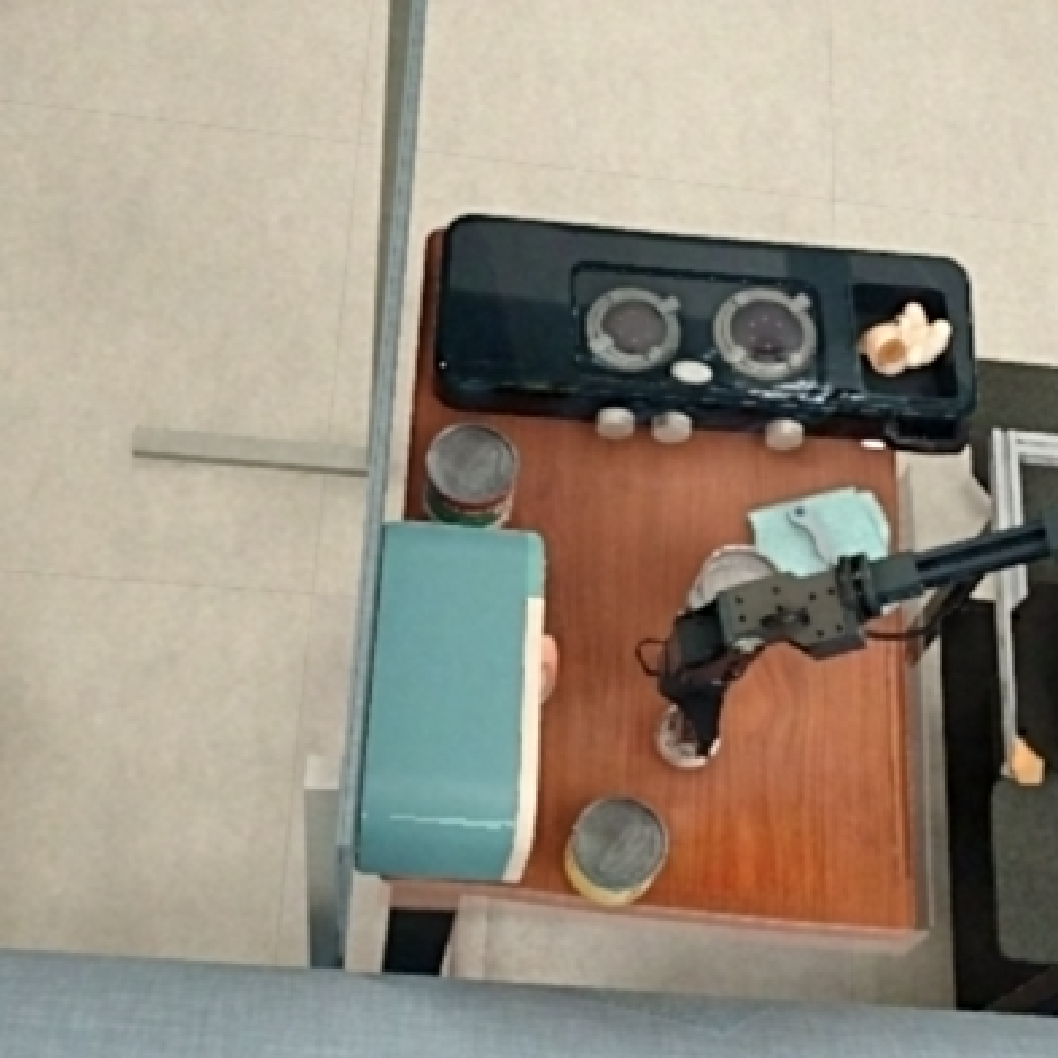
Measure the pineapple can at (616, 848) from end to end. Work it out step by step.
True size ≈ 7.3 cm
Opposite edges: (600, 899), (634, 796)
Size in the image = √((634 - 600)² + (899 - 796)²) = 108 px
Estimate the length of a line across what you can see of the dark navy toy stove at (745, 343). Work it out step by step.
True size ≈ 42.7 cm
Opposite edges: (436, 315), (977, 365)
Size in the image = √((977 - 436)² + (365 - 315)²) = 543 px
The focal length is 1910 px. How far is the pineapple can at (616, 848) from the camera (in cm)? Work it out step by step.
Distance from the camera = focal length × true size / size in the image = 1910 × 7.3 / 108 = 129.1 cm
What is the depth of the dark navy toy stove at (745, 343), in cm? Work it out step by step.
Distance from the camera = focal length × true size / size in the image = 1910 × 42.7 / 543 = 150.2 cm
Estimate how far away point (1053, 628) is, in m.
1.518
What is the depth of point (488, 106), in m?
2.409
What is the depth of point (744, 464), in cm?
149.9
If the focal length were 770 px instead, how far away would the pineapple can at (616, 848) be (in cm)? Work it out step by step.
Distance from the camera = focal length × true size / size in the image = 770 × 7.3 / 108 = 52.0 cm
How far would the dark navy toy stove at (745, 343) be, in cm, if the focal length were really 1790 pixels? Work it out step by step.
Distance from the camera = focal length × true size / size in the image = 1790 × 42.7 / 543 = 140.8 cm
